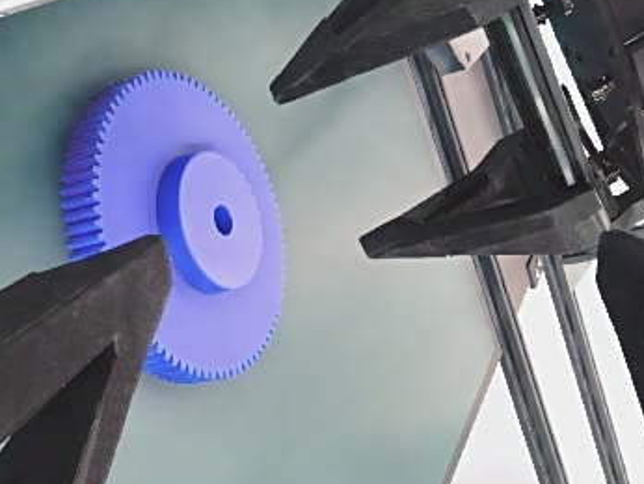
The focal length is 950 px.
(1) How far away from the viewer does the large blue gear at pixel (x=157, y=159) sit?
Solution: 0.367 m
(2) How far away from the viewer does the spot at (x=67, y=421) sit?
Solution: 0.140 m
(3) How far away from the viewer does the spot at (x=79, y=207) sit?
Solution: 0.338 m
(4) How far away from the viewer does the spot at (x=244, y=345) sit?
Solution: 0.394 m
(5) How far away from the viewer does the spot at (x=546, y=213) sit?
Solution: 0.352 m
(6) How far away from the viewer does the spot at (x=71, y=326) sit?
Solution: 0.127 m
